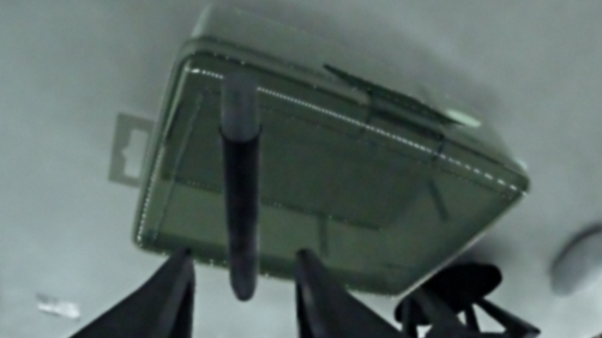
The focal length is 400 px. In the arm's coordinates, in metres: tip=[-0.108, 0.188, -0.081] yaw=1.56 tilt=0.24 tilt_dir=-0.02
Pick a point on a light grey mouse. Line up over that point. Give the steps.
Light grey mouse: pixel (588, 266)
Where the gripper would land: (245, 235)
Error right in the image ≈ 0.305 m
Error up in the image ≈ -0.121 m
Image right, in the arm's axes = (cos(yaw), sin(yaw)) = (cos(1.56), sin(1.56)) = (0.011, 1.000)
Image up, in the arm's axes = (-sin(yaw), cos(yaw)) = (-1.000, 0.011)
Move = error right × image right + error up × image up = 0.305 × (0.011, 1.000) + (-0.121) × (-1.000, 0.011) = (0.124, 0.304) m
Goal = tip + move = (-0.108, 0.188) + (0.124, 0.304) = (0.016, 0.492) m
Length of the move = √(0.124² + 0.304²) = 0.328 m
Lined up already (within 0.02 m)? 0.328 ≥ 0.02, so no
